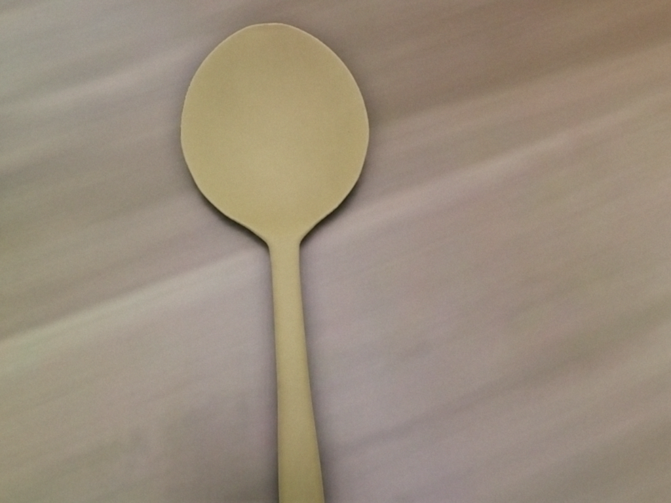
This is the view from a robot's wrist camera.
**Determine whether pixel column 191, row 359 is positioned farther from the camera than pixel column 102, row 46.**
No.

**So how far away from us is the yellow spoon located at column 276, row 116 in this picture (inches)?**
Approximately 5.6in.

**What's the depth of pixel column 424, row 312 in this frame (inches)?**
Approximately 5.4in.

